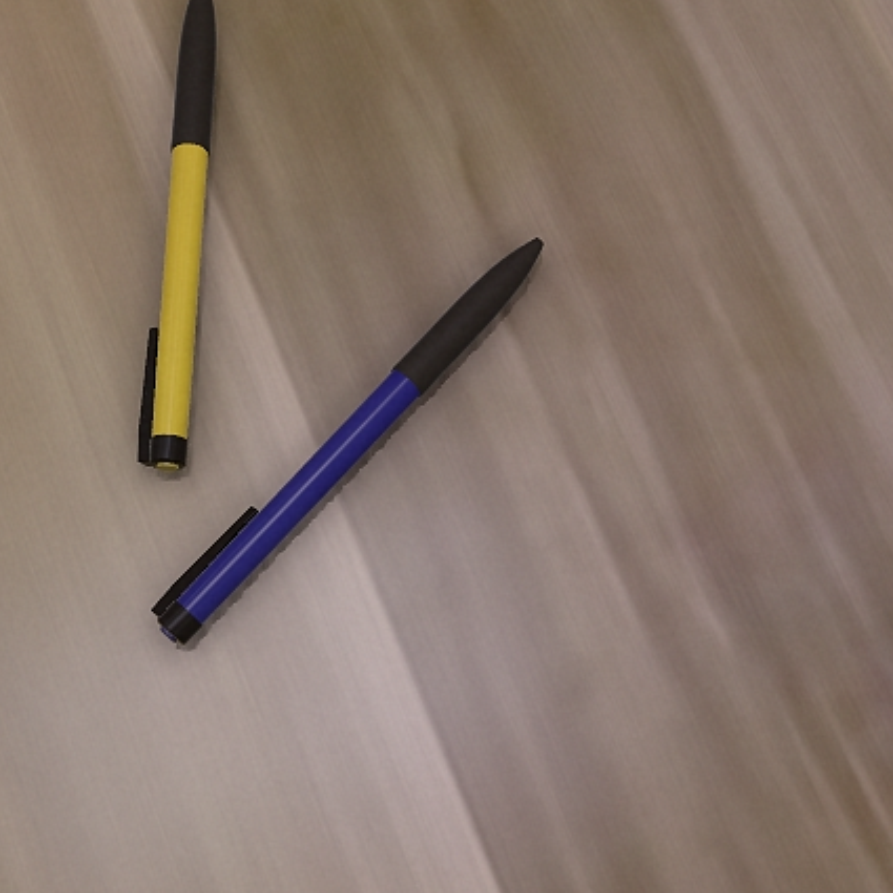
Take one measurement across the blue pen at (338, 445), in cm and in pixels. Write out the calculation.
Actual size ≈ 14.6 cm
Endpoints: (162, 632), (537, 237)
Size in pixels = sqrt((537 - 162)^2 + (632 - 237)^2) = 545 px
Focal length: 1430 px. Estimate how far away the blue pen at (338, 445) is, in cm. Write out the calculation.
Distance = focal length * actual size / size in pixels = 1430 * 14.6 / 545 = 38.3 cm
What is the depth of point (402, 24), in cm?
41.4
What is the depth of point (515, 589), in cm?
37.4
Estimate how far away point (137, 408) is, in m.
0.39
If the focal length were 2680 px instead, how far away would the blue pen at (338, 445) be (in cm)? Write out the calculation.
Distance = focal length * actual size / size in pixels = 2680 * 14.6 / 545 = 71.8 cm
